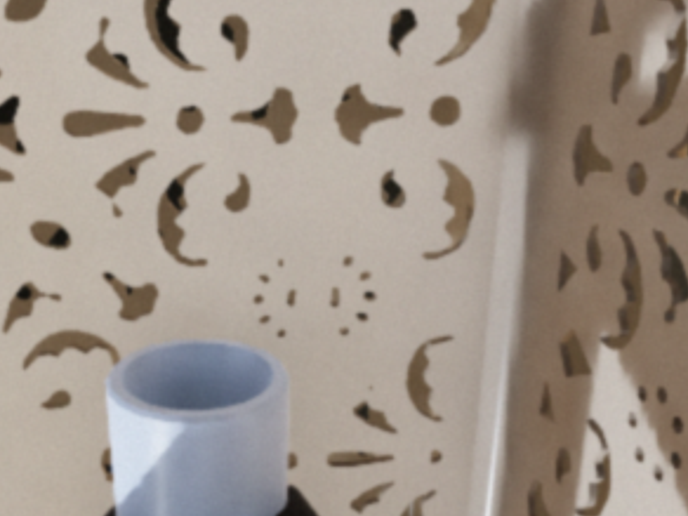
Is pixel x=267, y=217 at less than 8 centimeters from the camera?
No.

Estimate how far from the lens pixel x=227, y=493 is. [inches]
~3.8 inches.

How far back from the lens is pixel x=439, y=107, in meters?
~0.181 meters.

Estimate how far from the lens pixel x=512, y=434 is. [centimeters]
~15.2 centimeters.

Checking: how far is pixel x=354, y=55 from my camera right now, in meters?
~0.133 meters.

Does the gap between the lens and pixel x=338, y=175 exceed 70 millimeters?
Yes.

